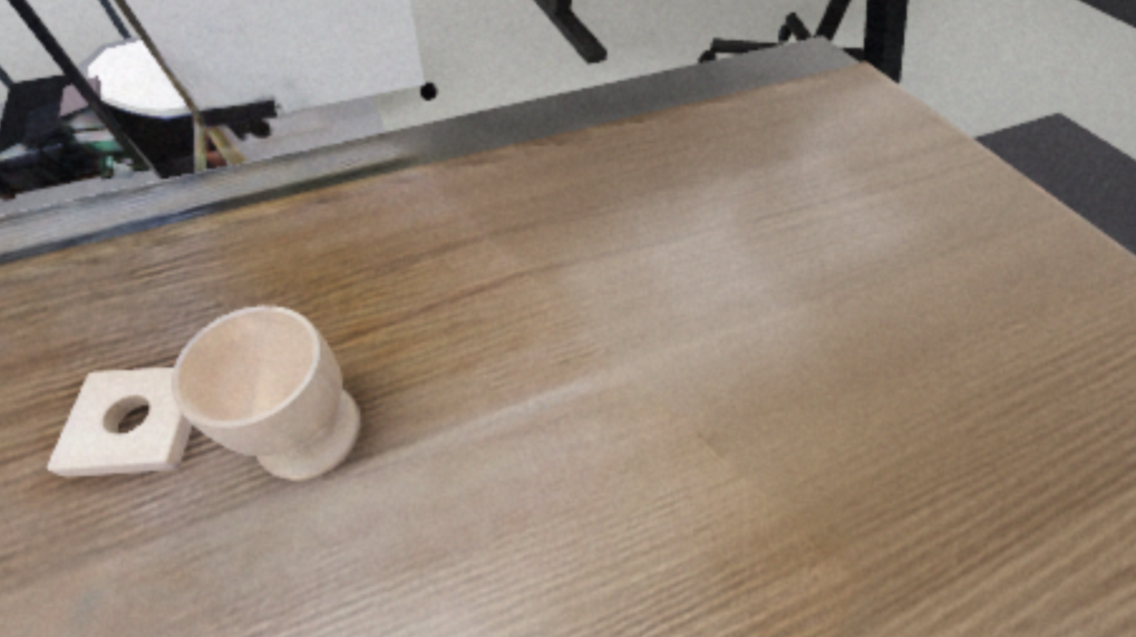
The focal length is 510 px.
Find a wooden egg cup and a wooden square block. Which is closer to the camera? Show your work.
Wooden egg cup: pixel (248, 394), depth: about 17.9 cm
Wooden square block: pixel (86, 431), depth: about 19.9 cm
Depths: 17.9 < 19.9
Closer to the camera: wooden egg cup
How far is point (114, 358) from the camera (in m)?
0.228
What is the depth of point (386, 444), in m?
0.209
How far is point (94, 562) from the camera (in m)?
0.182
